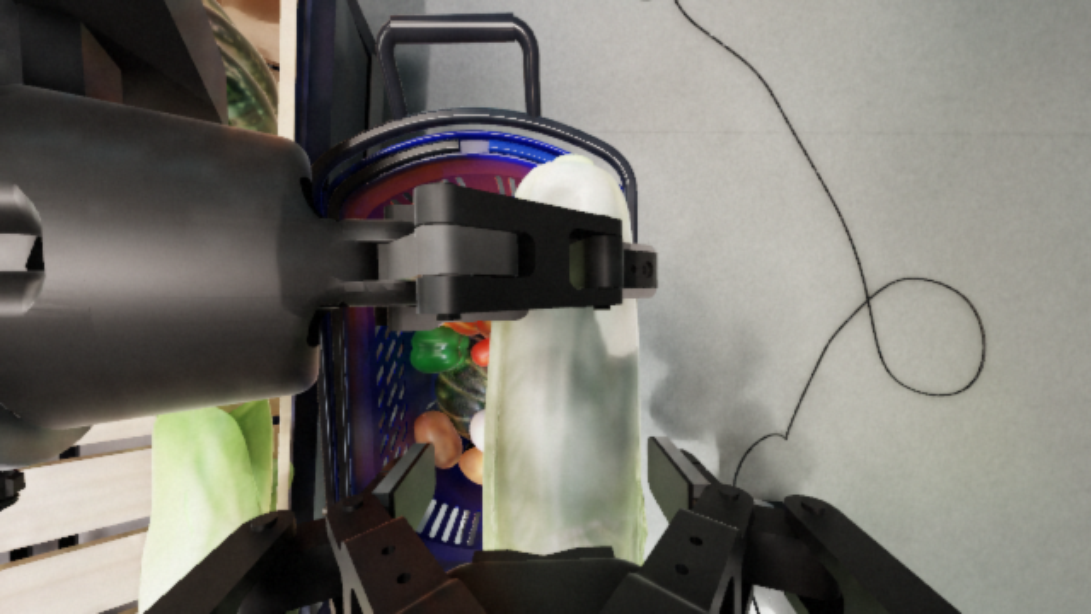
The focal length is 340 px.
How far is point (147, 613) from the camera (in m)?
0.06
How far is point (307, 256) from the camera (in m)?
0.08
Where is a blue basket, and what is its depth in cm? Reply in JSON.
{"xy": [433, 154], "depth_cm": 33.4}
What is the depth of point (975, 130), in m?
0.67
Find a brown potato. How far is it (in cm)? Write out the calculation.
Location: (445, 440)
Endpoints: (423, 412), (452, 465)
Span in pixels = √((452 - 423)² + (465 - 412)²) = 60 px
Physical span ≈ 8.7 cm
Distance from the camera = focal length · physical span / span in pixels = 340 · 8.7 / 60 = 49.3 cm
